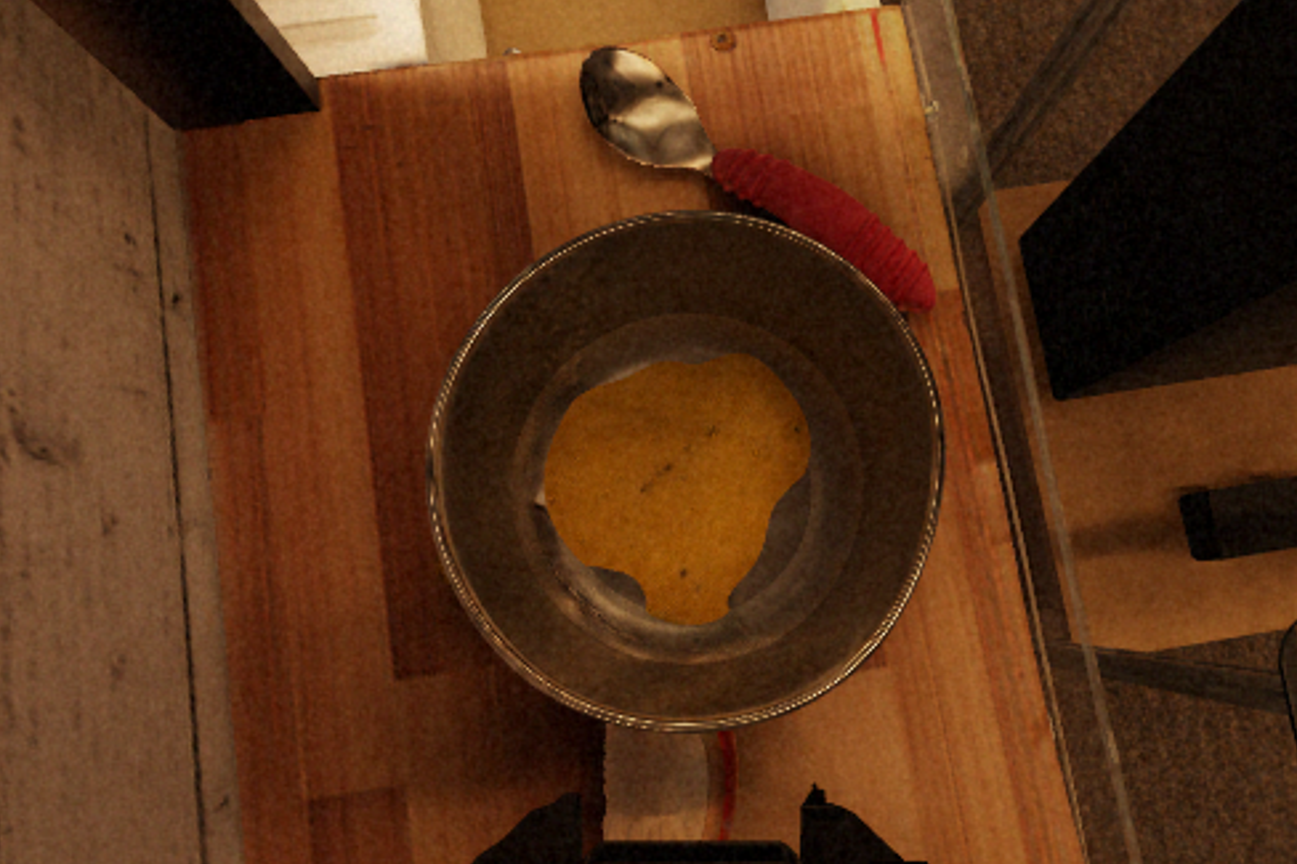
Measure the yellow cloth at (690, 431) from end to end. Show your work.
True size ~ 7.4 cm
Edge pixels: (615, 571), (733, 353)
Size in the image = sqrt((733 - 615)**2 + (571 - 353)**2) = 248 px
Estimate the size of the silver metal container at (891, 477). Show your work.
True size ~ 12.1 cm
Edge pixels: (685, 210), (685, 733)
Size in the image = 733 - 210 = 523 px
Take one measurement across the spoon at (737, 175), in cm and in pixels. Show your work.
True size ~ 13.6 cm
Edge pixels: (579, 68), (933, 308)
Size in the image = sqrt((933 - 579)**2 + (308 - 68)**2) = 428 px
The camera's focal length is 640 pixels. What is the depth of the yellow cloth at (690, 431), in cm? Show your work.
Depth = focal length * true size / size in the image = 640 * 7.4 / 248 = 19.1 cm
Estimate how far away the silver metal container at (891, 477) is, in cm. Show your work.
Depth = focal length * true size / size in the image = 640 * 12.1 / 523 = 14.8 cm
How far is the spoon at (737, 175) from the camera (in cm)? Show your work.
Depth = focal length * true size / size in the image = 640 * 13.6 / 428 = 20.3 cm
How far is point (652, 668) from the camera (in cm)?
16.5
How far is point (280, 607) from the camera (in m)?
0.194
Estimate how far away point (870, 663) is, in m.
0.195
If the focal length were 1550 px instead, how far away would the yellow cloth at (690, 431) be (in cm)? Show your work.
Depth = focal length * true size / size in the image = 1550 * 7.4 / 248 = 46.2 cm
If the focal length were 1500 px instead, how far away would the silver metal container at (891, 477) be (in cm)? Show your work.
Depth = focal length * true size / size in the image = 1500 * 12.1 / 523 = 34.7 cm
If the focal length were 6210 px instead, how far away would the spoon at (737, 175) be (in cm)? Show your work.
Depth = focal length * true size / size in the image = 6210 * 13.6 / 428 = 197.3 cm
